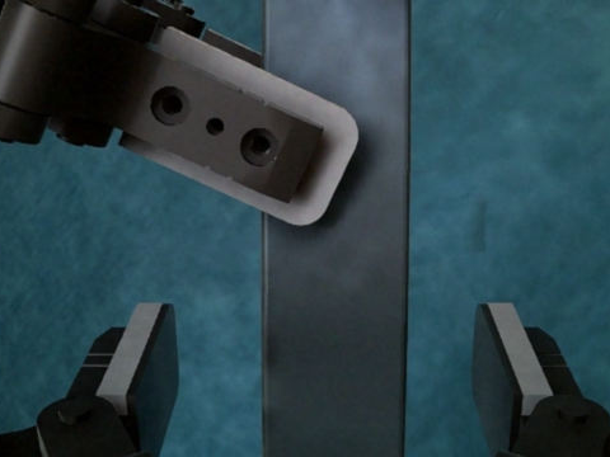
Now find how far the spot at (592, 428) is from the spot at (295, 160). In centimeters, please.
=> About 6.4 centimeters.
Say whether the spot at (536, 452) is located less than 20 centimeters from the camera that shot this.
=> Yes.
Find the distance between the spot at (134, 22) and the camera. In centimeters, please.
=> About 14.4 centimeters.
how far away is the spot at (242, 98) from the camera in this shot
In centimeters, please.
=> About 14.6 centimeters.
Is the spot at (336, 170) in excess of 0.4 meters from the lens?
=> No.
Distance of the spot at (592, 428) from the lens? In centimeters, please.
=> About 13.6 centimeters.
